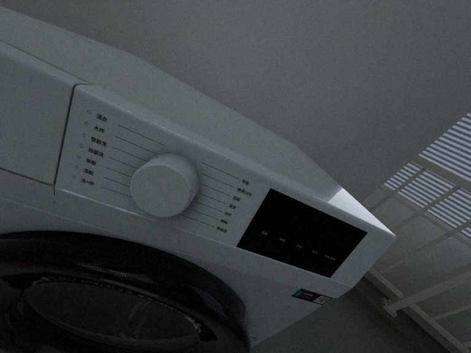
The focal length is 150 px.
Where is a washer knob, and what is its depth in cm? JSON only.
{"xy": [172, 192], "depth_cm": 12.2}
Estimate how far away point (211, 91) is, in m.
0.62
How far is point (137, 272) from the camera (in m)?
0.15
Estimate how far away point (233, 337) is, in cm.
19.8
